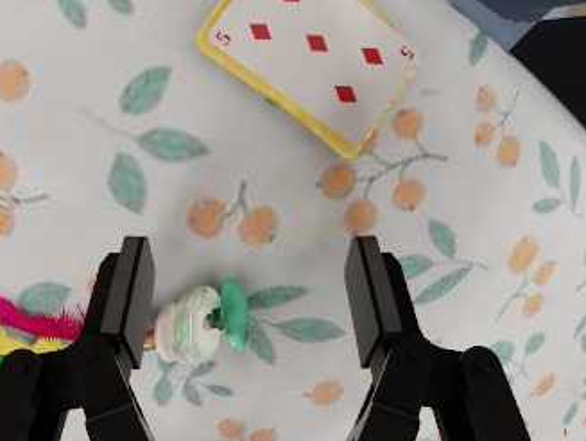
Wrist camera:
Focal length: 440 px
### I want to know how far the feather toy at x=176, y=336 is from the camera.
21.5 cm

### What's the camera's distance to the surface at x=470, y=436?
10.8 cm

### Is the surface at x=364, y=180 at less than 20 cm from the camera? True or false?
false

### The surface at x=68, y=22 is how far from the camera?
18.8 cm

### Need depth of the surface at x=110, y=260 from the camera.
12.5 cm

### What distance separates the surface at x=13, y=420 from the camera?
8.0 cm

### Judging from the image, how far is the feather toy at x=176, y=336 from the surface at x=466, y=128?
20.2 cm

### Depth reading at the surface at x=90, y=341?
9.9 cm

